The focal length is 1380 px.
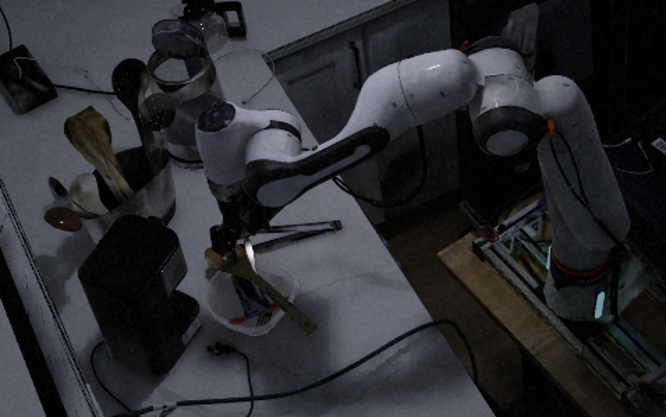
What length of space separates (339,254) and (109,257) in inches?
19.44

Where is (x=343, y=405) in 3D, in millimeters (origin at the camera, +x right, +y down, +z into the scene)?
(19, 358, 2518)

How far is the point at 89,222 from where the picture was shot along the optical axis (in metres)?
2.71

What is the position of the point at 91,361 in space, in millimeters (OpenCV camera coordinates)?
(-459, 291, 2624)

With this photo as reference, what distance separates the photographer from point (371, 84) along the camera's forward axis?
227.2cm

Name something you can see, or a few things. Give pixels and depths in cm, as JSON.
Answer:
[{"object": "black box", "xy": [18, 88], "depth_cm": 309.4}, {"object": "wooden spatula", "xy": [225, 265], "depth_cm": 268.8}]

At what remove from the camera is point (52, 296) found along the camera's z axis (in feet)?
9.03

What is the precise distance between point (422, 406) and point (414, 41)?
1.16 metres

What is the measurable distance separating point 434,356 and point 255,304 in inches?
13.99

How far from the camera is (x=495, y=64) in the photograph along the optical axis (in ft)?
7.48

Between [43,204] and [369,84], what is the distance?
947mm

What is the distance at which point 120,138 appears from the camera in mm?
3013

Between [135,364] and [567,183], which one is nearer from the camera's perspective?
[567,183]

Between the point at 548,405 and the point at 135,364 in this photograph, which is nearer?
the point at 135,364

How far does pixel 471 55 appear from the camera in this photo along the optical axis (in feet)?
7.55

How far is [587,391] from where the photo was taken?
2.70 meters

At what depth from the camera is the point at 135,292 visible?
7.929ft

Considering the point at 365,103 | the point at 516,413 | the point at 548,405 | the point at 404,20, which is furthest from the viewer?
the point at 516,413
